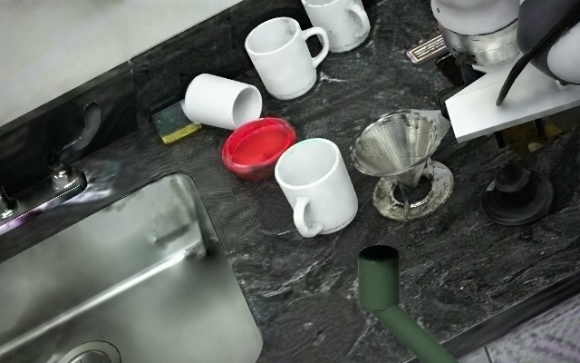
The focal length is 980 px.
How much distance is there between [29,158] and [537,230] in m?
0.75

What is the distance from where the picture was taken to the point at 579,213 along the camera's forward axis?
106.9cm

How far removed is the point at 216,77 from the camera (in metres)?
1.37

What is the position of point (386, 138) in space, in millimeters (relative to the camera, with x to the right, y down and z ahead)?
(115, -51, 1166)

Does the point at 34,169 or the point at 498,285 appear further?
the point at 34,169

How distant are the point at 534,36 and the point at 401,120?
0.43 meters

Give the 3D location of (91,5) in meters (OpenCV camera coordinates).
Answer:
(-0.273, -0.241, 1.351)

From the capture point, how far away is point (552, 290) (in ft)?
3.37

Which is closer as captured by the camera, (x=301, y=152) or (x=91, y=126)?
(x=301, y=152)

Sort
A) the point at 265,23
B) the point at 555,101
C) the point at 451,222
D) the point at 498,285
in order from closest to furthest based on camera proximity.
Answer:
the point at 555,101 → the point at 498,285 → the point at 451,222 → the point at 265,23

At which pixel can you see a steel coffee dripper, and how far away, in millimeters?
(410, 147), 1164 millimeters

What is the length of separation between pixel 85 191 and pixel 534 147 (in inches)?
25.32

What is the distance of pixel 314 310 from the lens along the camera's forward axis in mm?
1103

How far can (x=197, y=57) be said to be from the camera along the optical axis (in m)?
1.43

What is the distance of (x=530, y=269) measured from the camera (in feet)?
3.41

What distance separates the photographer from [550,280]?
3.351ft

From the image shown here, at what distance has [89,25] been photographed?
1.37 meters

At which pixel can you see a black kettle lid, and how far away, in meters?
[526, 192], 1.089 meters

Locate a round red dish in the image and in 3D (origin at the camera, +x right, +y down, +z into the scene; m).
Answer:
[244,157], at (-0.062, -0.032, 1.323)

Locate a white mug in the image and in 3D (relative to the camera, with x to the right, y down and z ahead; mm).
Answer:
(308, 172), at (23, -10, 1198)

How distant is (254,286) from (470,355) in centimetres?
26.6

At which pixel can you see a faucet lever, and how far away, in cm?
(88, 133), 139.1 cm
